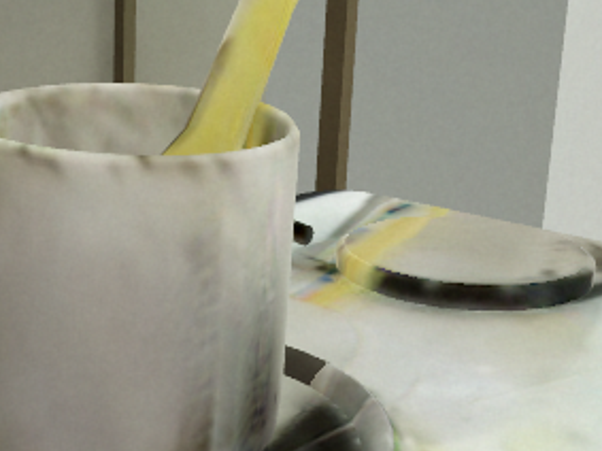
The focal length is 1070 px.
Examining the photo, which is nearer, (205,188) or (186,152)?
(205,188)

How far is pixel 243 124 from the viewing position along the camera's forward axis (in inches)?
10.27

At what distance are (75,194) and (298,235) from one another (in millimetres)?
170

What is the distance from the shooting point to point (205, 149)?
25.4 cm

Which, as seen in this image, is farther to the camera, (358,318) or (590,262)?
(590,262)

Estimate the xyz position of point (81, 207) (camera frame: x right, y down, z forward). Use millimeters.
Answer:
(-43, -4, 208)

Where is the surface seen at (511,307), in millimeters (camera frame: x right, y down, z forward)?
(69, 27, 352)

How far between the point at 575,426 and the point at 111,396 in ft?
0.40

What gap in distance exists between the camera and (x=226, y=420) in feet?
0.77

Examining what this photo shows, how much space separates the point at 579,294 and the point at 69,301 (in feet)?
0.69

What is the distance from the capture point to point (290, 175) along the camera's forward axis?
0.23 metres

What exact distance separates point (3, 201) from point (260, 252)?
54 mm

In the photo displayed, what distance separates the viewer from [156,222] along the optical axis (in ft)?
0.69

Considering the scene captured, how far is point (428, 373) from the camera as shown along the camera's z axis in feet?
0.99

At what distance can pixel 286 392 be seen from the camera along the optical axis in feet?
0.94

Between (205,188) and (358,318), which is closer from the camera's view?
(205,188)

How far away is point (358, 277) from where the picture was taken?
14.66 inches
